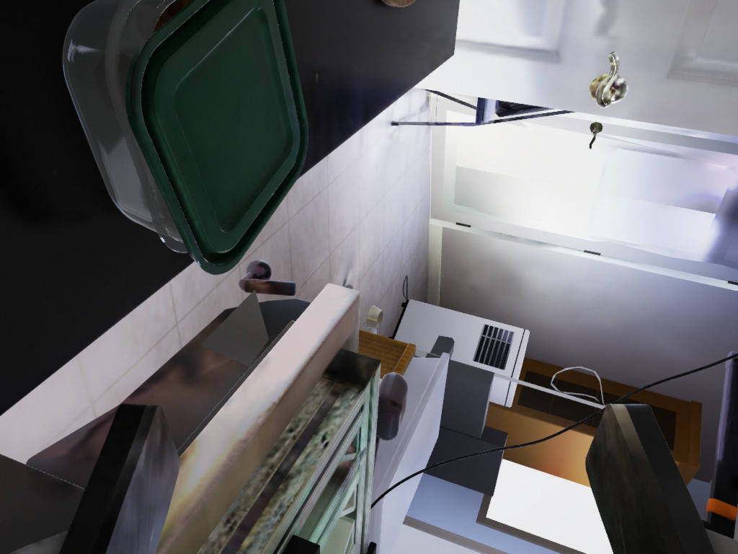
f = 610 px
> Report the depth value at the green lid at <192, 110>.
7.4 inches
> Along the viewing direction, how far away is the surface at <56, 495>?
14.7 inches
> Could you estimate how far the surface at <339, 133> is from the camera?
15.7 inches
